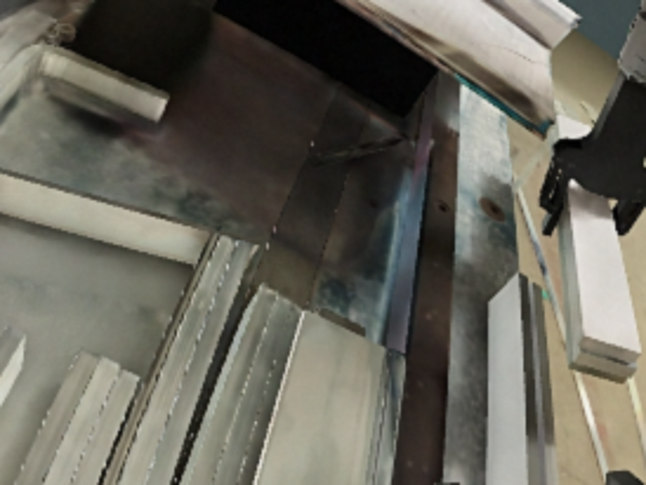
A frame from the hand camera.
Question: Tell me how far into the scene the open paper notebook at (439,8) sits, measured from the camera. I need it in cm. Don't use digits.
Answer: Forty-five centimetres

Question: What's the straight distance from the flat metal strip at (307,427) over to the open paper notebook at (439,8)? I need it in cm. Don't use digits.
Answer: Thirty-three centimetres

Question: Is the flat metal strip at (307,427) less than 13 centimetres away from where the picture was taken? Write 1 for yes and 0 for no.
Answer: 0

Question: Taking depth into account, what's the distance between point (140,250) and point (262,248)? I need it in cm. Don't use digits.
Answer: Eight centimetres

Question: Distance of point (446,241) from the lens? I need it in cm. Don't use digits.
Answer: Forty-six centimetres

